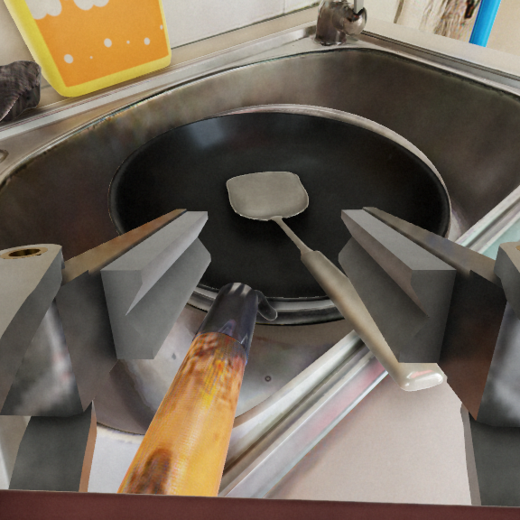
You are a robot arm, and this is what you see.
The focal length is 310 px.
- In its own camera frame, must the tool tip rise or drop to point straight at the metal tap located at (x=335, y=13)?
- up
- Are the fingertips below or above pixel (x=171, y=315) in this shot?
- above
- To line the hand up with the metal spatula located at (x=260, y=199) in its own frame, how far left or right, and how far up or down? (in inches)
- left by 0.7 inches; down by 1.1 inches
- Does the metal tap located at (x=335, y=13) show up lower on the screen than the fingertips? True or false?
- false
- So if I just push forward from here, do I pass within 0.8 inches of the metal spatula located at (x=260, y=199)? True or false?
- false
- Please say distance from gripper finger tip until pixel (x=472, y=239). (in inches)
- 6.7 inches
